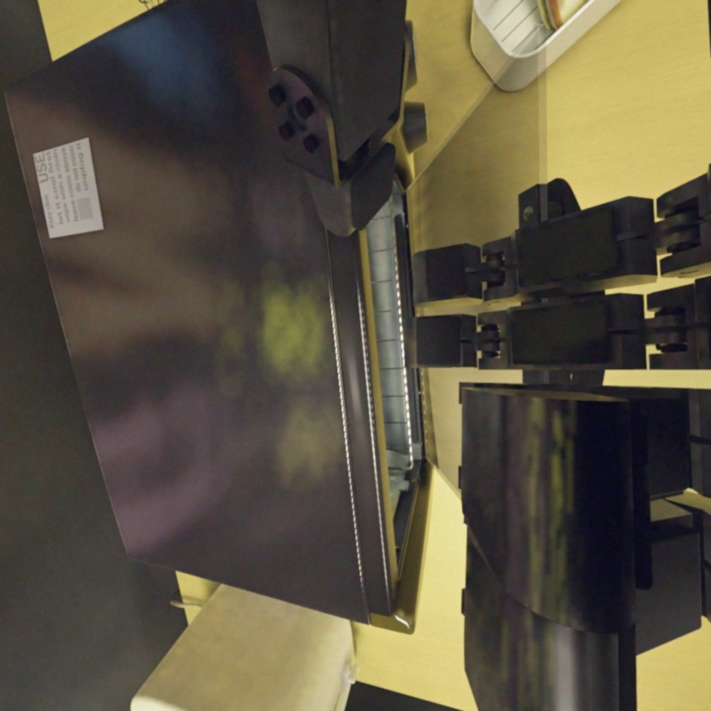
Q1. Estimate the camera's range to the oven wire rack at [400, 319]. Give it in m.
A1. 0.268

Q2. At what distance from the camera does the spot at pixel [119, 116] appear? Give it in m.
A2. 0.168

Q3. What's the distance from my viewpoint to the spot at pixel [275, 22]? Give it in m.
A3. 0.063

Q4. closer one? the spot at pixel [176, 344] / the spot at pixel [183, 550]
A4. spot at pixel [176, 344]

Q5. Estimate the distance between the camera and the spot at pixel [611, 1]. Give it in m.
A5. 0.232

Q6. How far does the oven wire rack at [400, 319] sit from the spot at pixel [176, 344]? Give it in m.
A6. 0.171

